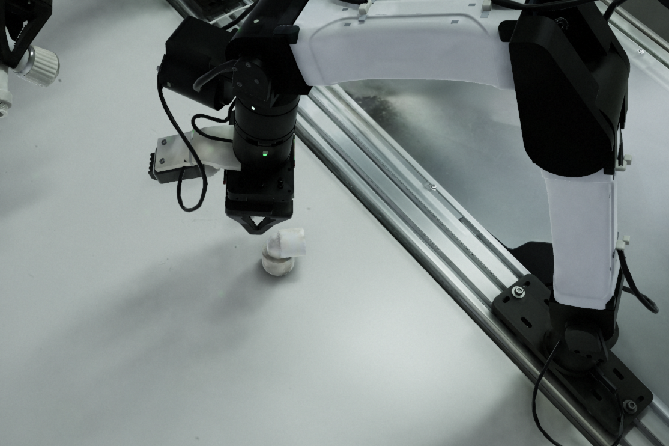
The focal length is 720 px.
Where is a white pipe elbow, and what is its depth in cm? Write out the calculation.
Location: (281, 244)
Edges: (261, 254), (306, 250)
Span in pixels = √((306 − 261)² + (254 − 250)²) = 45 px
Physical span ≈ 5.4 cm
Distance = focal length × physical span / span in pixels = 720 × 5.4 / 45 = 86.4 cm
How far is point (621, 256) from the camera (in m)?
0.661
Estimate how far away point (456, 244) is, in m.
0.915
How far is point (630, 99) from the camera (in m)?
1.086
